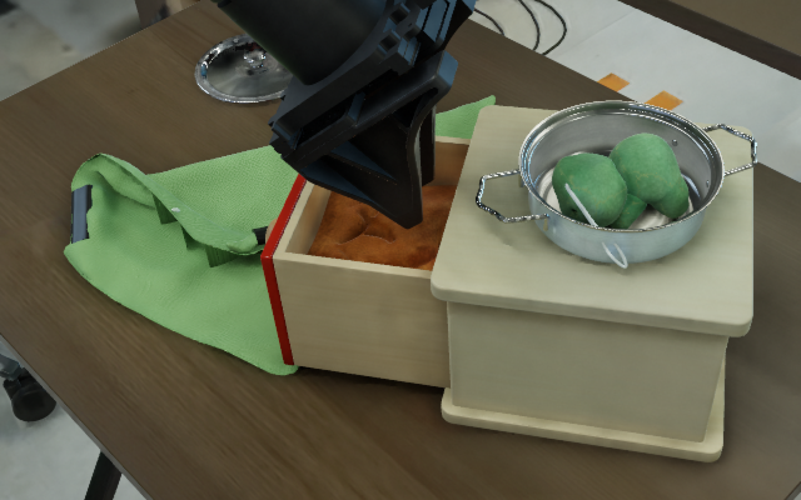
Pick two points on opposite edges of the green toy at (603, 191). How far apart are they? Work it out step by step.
Actual size ≈ 6.2 cm
Edges: (559, 206), (679, 168)
Apparent size = √((679 - 559)² + (206 - 168)²) = 126 px
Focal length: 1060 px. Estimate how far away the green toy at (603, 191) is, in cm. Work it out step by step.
Distance = focal length · actual size / apparent size = 1060 · 6.2 / 126 = 52.2 cm
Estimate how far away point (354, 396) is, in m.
0.603
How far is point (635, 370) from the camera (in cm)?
52.7
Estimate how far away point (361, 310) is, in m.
0.562
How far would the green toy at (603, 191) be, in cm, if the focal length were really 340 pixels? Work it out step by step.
Distance = focal length · actual size / apparent size = 340 · 6.2 / 126 = 16.7 cm
